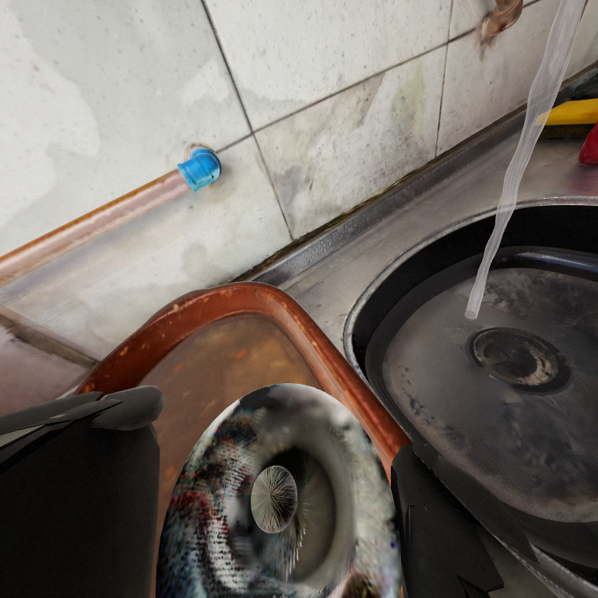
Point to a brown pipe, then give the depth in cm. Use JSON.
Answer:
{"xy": [51, 247], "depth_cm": 19.4}

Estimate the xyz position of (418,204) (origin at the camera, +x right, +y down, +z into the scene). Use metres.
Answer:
(0.241, -0.191, 0.410)

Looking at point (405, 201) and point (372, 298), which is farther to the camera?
point (405, 201)

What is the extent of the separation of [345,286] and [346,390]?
0.207 m

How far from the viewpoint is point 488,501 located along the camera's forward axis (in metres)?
0.035

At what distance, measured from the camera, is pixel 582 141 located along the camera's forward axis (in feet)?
1.278

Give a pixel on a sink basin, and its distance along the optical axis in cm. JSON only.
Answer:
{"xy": [413, 266], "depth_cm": 35.0}

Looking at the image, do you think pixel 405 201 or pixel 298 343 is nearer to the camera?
pixel 298 343

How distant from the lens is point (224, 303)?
294 mm

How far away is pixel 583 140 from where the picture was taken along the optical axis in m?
0.390

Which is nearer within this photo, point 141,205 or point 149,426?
point 149,426

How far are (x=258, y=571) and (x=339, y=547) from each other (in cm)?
2.3

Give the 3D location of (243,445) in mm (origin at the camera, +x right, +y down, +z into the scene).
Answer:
(-17, 46, 64)

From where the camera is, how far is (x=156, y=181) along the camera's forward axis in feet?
0.682

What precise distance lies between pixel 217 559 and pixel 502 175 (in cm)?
62.3

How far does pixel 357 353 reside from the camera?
282 mm

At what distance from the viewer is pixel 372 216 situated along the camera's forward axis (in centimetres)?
39.8

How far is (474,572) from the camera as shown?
2.9 centimetres

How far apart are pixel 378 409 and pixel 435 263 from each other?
0.341 m
